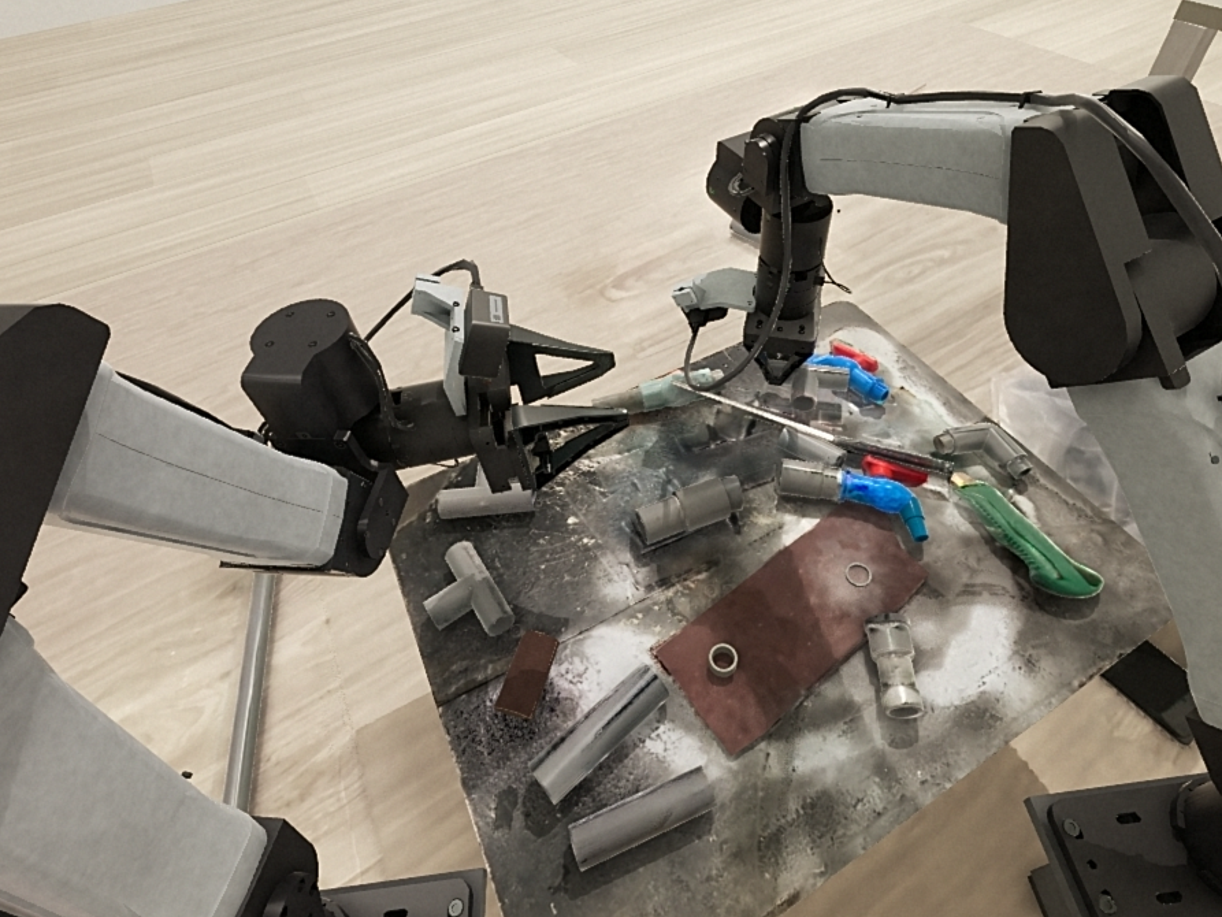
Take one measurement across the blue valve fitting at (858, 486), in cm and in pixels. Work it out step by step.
Physical size: about 12.6 cm
Edge pixels: (782, 461), (922, 507)
Apparent size = sqrt((922 - 782)^2 + (507 - 461)^2) = 147 px
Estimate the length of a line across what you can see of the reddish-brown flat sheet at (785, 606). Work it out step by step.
Physical size: about 9.6 cm
Edge pixels: (757, 570), (833, 666)
Apparent size = sqrt((833 - 757)^2 + (666 - 570)^2) = 122 px
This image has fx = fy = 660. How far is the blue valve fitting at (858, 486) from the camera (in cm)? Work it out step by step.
Depth = focal length * physical size / apparent size = 660 * 12.6 / 147 = 56.6 cm
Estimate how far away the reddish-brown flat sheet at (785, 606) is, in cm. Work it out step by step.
Depth = focal length * physical size / apparent size = 660 * 9.6 / 122 = 51.9 cm
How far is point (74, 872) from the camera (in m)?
0.230
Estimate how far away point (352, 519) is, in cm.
38.5
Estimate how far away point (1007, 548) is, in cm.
57.4
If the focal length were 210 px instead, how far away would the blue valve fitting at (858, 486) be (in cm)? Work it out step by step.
Depth = focal length * physical size / apparent size = 210 * 12.6 / 147 = 18.0 cm
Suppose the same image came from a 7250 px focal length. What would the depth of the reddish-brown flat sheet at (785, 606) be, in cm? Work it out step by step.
Depth = focal length * physical size / apparent size = 7250 * 9.6 / 122 = 570.5 cm
